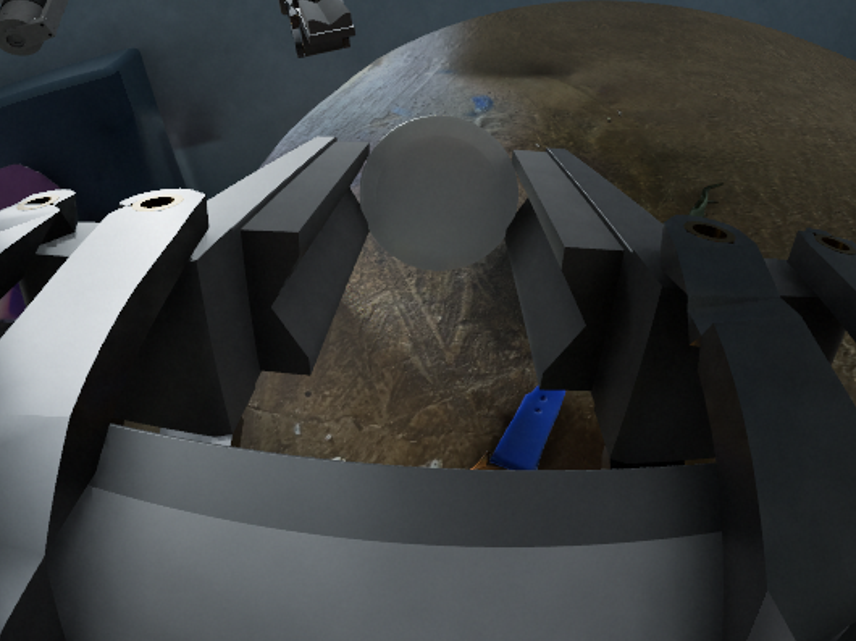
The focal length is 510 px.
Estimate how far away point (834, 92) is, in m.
0.489
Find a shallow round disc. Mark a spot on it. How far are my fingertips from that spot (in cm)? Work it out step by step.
Where the fingertips would meet: pixel (438, 191), depth ≈ 11.2 cm
Shallow round disc: pixel (440, 165), depth ≈ 10.8 cm
Forward = object depth - fingertip depth = 10.8 - 11.2 = -0.4 cm
Right of the fingertips ≈ 0.0 cm
Down from the fingertips ≈ -0.5 cm
Distance = √(forward² + right² + down²) = √((-0.4)² + 0.0² + (-0.5)²) = 0.6 cm
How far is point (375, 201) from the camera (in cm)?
11.1
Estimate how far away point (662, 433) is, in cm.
5.3
